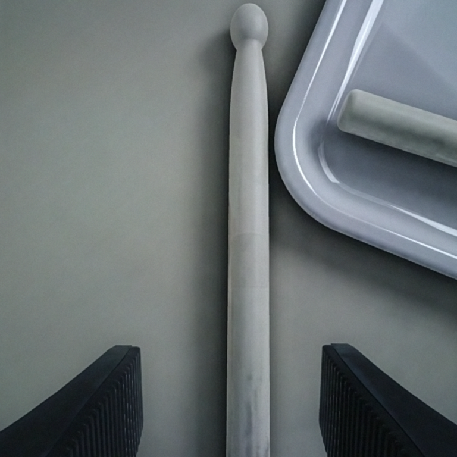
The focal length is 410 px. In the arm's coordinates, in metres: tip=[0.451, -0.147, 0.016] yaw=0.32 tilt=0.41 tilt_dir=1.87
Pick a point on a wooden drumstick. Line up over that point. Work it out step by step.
Wooden drumstick: at (400, 118)
Going straight down, the gripper lands at: (228, 358)
Gap right in the image ~ 0.057 m
Gap up in the image ~ 0.079 m
Image right, in the arm's axes = (cos(yaw), sin(yaw)) = (cos(0.32), sin(0.32)) = (0.949, 0.315)
Image up, in the arm's axes = (-sin(yaw), cos(yaw)) = (-0.315, 0.949)
Move = gap right * image right + gap up * image up = 0.057 * (0.949, 0.315) + 0.079 * (-0.315, 0.949) = (0.029, 0.093) m
New position = tip + move = (0.451, -0.147) + (0.029, 0.093) = (0.480, -0.054) m
Length of the move = sqrt(0.029**2 + 0.093**2) = 0.097 m
Already lined up (within 0.02 m)? 0.097 >= 0.02, so no
